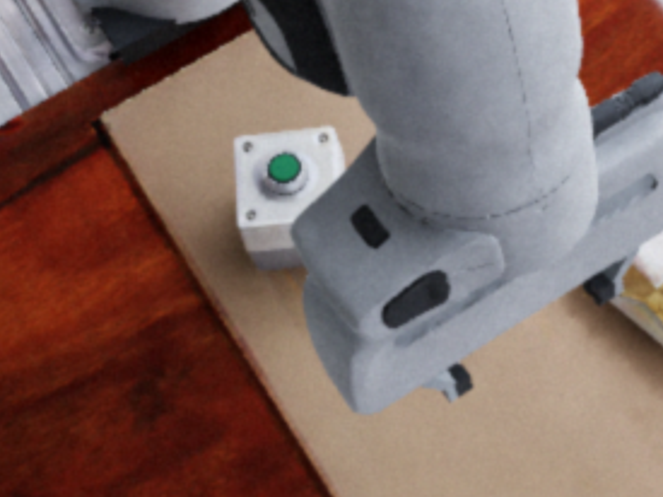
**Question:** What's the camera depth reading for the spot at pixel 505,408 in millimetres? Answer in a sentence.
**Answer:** Measured from the camera, the spot at pixel 505,408 is 842 millimetres away.

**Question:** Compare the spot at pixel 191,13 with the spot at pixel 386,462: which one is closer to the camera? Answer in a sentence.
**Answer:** Between the spot at pixel 191,13 and the spot at pixel 386,462, the one more in the foreground is the spot at pixel 386,462.

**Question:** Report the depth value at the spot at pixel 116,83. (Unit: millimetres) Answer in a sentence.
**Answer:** The spot at pixel 116,83 is at a depth of 1001 millimetres.

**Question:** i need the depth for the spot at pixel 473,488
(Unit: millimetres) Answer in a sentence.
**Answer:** The range from the camera to the spot at pixel 473,488 is 823 millimetres.

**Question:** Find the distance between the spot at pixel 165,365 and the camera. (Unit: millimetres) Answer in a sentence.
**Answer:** From where the picture was taken, the spot at pixel 165,365 is about 898 millimetres away.

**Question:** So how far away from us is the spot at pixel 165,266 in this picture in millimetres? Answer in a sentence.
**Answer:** The camera sees the spot at pixel 165,266 at a depth of 930 millimetres.

